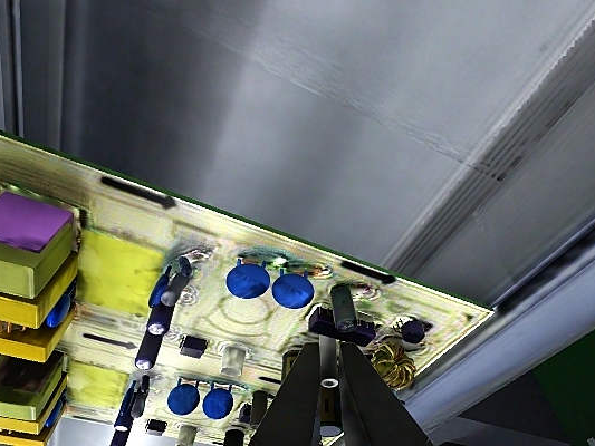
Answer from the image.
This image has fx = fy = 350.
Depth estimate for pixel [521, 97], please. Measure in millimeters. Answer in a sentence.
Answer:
Looking through the camera, pixel [521, 97] is about 118 mm away.
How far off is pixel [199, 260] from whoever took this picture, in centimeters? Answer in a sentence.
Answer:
In this image, the depth of pixel [199, 260] is roughly 9.0 cm.
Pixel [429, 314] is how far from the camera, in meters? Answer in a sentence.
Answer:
Measured from the camera, pixel [429, 314] is 0.102 m away.
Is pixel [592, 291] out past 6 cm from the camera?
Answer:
Yes
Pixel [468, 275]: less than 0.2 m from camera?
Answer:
Yes
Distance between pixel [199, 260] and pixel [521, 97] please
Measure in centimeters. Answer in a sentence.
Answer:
As the crow flies, pixel [199, 260] to pixel [521, 97] is 11.8 cm.
